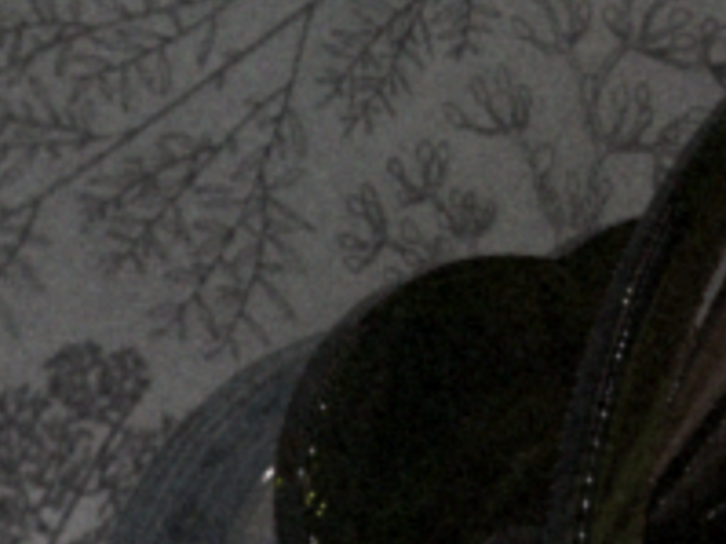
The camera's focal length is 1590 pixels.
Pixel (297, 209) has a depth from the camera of 11 inches.
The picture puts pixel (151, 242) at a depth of 11 inches.
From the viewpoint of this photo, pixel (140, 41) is 11 inches away.
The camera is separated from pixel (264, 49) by 11 inches.
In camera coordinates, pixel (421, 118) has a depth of 12 inches.
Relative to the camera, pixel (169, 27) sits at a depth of 11 inches.
